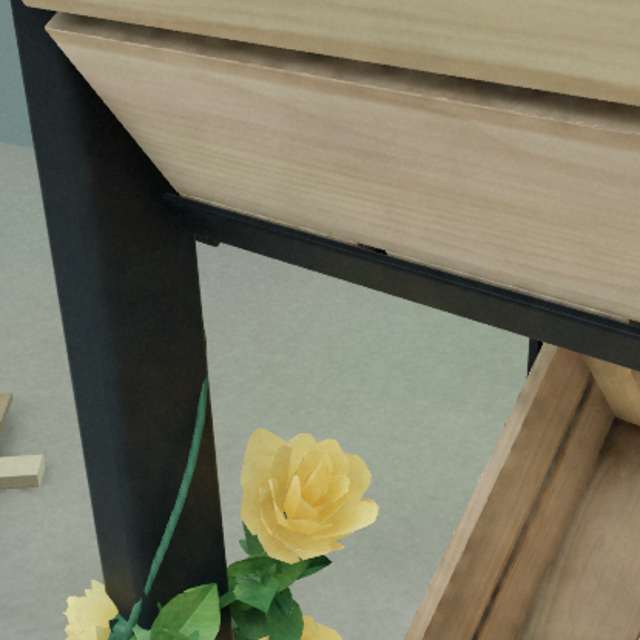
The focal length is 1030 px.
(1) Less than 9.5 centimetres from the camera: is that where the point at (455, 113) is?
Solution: no
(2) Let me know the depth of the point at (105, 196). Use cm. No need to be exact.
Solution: 29 centimetres.
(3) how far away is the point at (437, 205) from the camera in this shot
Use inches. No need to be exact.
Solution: Approximately 9 inches.
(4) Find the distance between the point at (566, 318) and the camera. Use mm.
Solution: Somewhere near 224 millimetres.
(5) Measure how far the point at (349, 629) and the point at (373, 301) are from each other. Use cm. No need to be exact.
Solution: Around 89 centimetres.
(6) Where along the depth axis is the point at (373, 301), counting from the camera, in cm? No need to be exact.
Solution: 200 centimetres from the camera.
